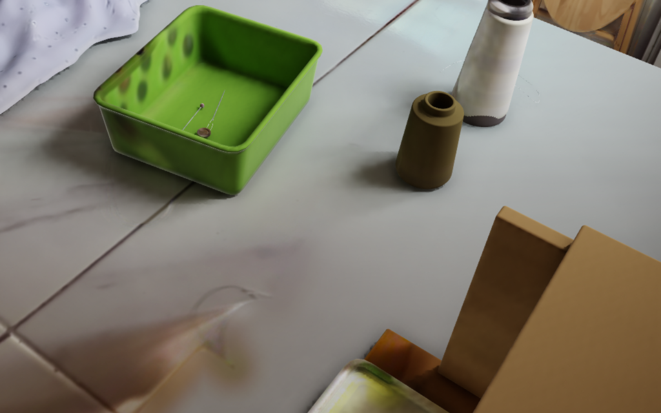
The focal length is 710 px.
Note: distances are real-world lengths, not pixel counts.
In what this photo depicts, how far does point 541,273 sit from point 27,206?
357 mm

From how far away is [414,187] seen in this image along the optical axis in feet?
1.800

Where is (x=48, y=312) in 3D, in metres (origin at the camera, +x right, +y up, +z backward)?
(-0.176, -0.066, -0.445)

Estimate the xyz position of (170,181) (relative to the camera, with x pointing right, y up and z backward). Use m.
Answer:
(-0.119, 0.018, -0.531)

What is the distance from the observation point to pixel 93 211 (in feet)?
1.655

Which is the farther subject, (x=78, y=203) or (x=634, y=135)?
(x=634, y=135)

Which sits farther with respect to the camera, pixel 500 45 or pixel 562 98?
pixel 562 98

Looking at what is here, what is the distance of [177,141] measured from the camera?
0.501 m

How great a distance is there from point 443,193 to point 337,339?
0.157 meters

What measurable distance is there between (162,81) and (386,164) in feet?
0.642

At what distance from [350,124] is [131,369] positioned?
0.272m

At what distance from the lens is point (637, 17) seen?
6.130 ft

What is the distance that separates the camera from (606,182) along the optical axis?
57.1cm

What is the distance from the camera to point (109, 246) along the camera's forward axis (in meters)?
0.485

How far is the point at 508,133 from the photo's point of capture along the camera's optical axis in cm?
60.3

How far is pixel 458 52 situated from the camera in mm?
679
